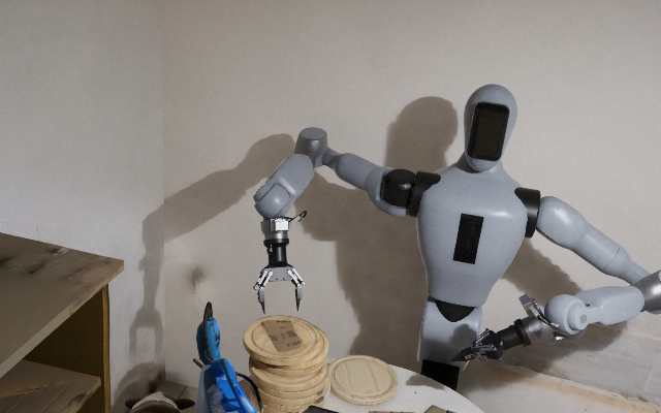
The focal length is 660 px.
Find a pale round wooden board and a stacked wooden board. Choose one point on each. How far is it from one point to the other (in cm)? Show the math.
Pale round wooden board: pixel (347, 377), depth ≈ 184.5 cm
Stacked wooden board: pixel (255, 341), depth ≈ 170.1 cm
Gap across the image ≈ 27.4 cm
Depth gap = 184.5 - 170.1 = 14.4 cm
Straight-line distance = √(gap across the image² + depth gap²) = √(27.4² + 14.4²) = 31.0 cm
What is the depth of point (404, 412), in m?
1.757
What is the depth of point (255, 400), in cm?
170.3
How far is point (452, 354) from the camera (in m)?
2.075
